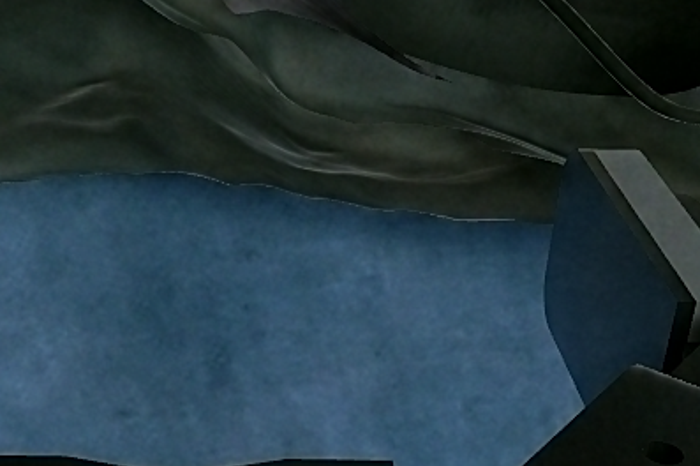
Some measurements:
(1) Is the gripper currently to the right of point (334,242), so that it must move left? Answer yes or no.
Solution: No.
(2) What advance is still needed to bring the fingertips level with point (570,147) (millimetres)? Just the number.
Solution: 31
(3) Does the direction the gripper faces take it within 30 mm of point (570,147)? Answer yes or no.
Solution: No.
